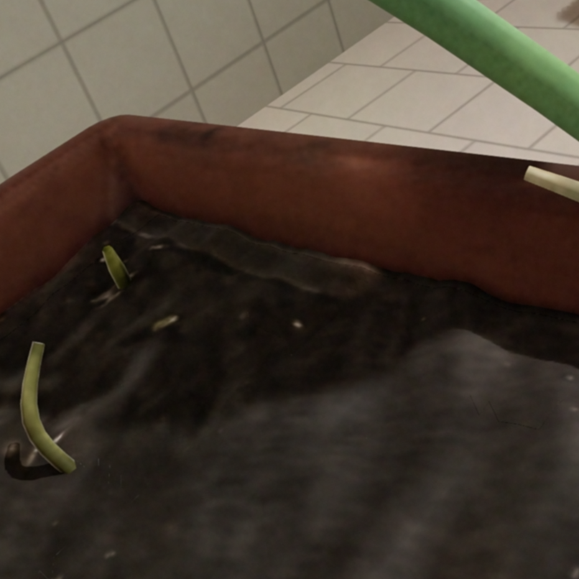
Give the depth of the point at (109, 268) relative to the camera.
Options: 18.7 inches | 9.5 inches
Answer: 9.5 inches
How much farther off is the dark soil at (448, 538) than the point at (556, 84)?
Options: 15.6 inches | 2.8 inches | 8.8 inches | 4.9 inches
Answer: 2.8 inches
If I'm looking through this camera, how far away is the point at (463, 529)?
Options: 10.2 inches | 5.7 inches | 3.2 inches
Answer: 5.7 inches
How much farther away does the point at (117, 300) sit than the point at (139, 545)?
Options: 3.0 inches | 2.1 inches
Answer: 3.0 inches
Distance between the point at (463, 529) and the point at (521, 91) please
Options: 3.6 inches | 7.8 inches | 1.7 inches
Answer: 3.6 inches
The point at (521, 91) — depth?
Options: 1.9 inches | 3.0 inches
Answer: 3.0 inches
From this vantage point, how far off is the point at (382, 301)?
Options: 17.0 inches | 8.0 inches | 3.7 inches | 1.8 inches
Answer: 8.0 inches
